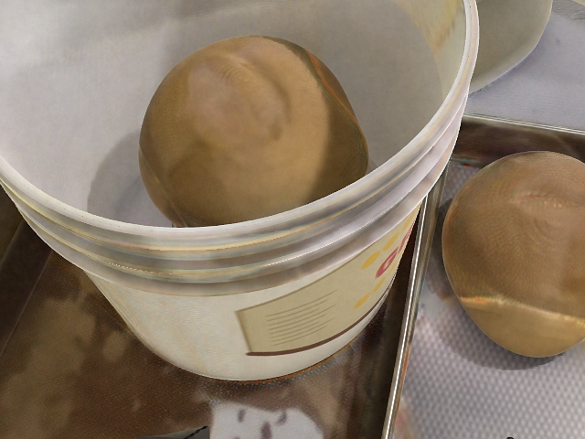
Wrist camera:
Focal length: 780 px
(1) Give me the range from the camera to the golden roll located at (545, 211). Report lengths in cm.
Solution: The golden roll located at (545, 211) is at a depth of 40.0 centimeters.
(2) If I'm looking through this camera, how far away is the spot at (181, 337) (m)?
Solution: Looking through the camera, the spot at (181, 337) is about 0.375 meters away.
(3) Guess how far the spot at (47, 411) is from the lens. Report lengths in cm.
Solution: The estimated depth of the spot at (47, 411) from the camera is 42.9 centimeters.
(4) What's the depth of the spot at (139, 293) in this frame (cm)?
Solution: The spot at (139, 293) sits 32.7 centimeters from the camera.
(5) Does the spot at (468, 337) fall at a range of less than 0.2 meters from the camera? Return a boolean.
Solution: false
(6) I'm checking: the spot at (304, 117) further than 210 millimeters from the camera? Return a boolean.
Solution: true
